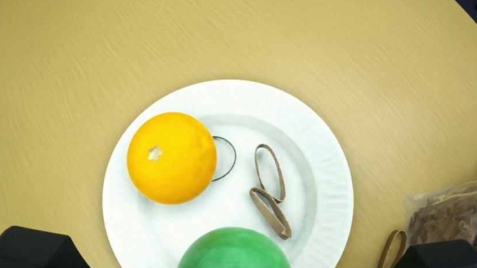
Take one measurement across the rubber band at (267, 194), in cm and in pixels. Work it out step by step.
Real size ≈ 7.8 cm
Edge pixels: (260, 144), (273, 229)
Apparent size = √((273 - 260)² + (229 - 144)²) = 86 px
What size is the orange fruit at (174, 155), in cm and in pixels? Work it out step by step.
Real size ≈ 7.2 cm
Edge pixels: (139, 191), (204, 126)
Apparent size = √((204 - 139)² + (191 - 126)²) = 92 px
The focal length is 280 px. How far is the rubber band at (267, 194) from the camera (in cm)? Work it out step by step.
Depth = focal length × real size / apparent size = 280 × 7.8 / 86 = 25.4 cm
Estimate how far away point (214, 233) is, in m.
0.165
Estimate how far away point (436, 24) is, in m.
0.308
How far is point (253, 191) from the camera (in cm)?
24.5
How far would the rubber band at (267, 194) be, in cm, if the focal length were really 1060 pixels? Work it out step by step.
Depth = focal length × real size / apparent size = 1060 × 7.8 / 86 = 96.1 cm
